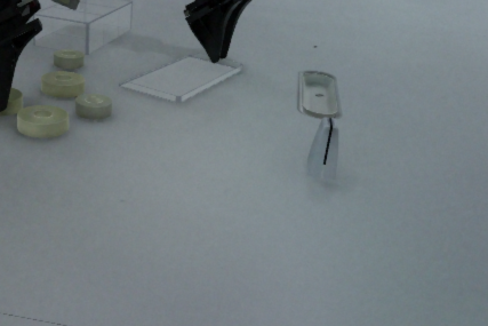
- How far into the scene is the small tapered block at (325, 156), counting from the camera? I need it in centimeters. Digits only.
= 67.9
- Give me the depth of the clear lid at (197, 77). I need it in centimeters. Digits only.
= 95.9
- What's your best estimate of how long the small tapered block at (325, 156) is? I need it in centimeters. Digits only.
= 6.7
